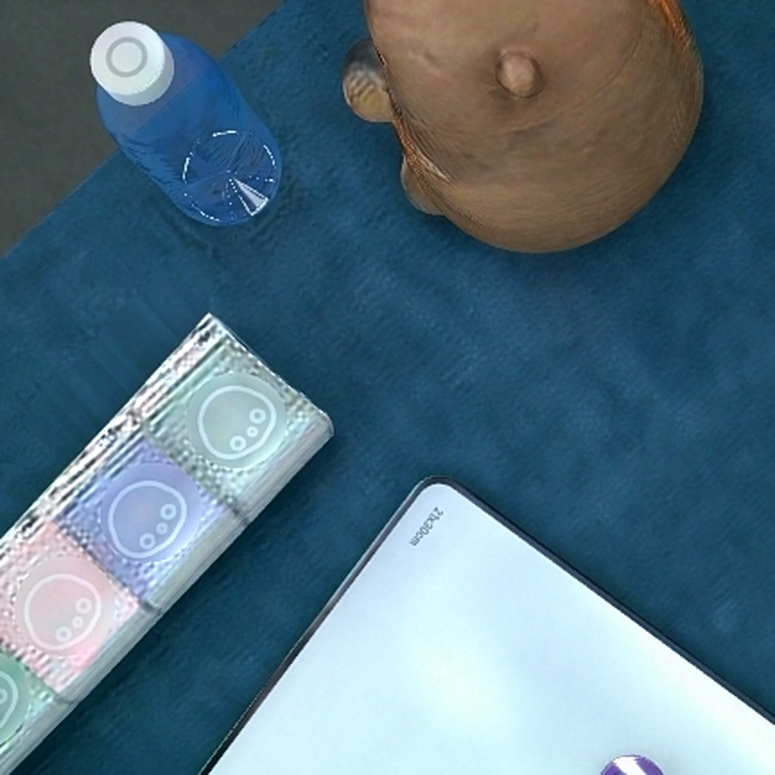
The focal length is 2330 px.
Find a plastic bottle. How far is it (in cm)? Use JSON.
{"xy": [230, 173], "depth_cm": 100.3}
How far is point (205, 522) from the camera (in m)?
1.01
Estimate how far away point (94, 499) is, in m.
1.01
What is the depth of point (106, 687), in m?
1.04
